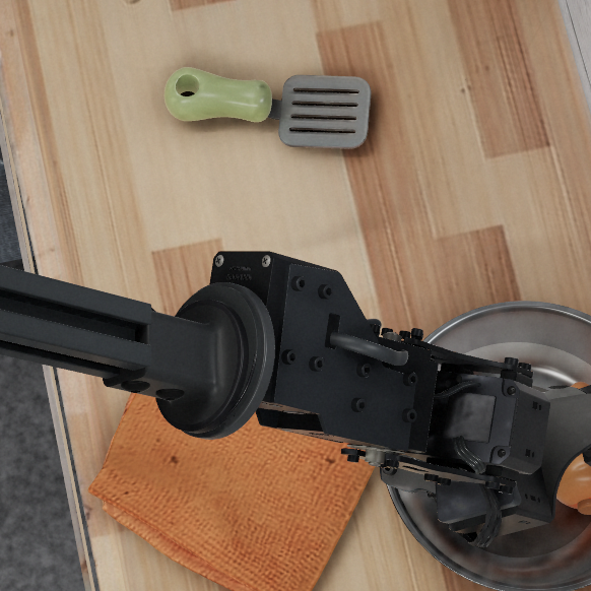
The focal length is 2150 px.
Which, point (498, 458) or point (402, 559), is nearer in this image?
point (498, 458)

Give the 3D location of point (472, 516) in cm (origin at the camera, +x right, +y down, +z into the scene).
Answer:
(6.4, 8.0, 77.7)

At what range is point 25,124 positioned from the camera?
3.102 ft

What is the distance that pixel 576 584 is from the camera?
84.1 centimetres

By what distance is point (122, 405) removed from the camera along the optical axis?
35.78 inches

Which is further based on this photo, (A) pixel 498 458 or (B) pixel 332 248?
(B) pixel 332 248

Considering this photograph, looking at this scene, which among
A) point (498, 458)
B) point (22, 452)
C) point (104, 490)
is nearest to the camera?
point (498, 458)

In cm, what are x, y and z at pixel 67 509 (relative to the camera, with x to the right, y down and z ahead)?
(-15.9, 14.9, 150.3)

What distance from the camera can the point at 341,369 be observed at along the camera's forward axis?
0.69 metres

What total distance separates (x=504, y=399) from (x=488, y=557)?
0.558 feet

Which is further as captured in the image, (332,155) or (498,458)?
(332,155)

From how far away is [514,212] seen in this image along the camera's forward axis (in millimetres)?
937

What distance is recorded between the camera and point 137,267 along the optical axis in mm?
927

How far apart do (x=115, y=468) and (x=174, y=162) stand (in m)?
0.14

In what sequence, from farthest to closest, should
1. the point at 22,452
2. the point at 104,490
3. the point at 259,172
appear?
1. the point at 22,452
2. the point at 259,172
3. the point at 104,490

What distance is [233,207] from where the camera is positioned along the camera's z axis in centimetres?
93.6

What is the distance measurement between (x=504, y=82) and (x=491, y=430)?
0.855 ft

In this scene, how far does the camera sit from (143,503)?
880 millimetres

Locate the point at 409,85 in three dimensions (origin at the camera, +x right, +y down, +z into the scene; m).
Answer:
(0.051, -0.093, 0.954)

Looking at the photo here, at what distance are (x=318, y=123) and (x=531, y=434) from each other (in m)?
0.24

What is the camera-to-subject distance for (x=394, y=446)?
706mm

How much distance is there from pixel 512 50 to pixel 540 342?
14.2cm

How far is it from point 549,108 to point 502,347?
0.384 ft
